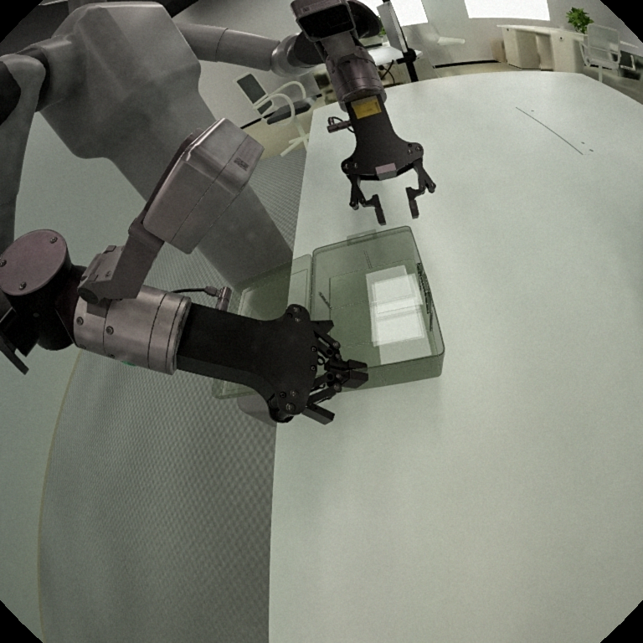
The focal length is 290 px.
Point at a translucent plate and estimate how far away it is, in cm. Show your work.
Position in the image: (391, 291)
Edges: (375, 298), (419, 288)
Size in the image = √((419 - 375)² + (298 - 288)²) = 45 px
Real size ≈ 4.8 cm
Depth = focal length × real size / size in the image = 290 × 4.8 / 45 = 30.9 cm
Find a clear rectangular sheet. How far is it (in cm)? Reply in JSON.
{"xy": [402, 331], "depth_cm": 27.0}
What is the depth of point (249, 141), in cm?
9.5
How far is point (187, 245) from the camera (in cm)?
9.8
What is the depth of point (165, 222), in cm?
8.9
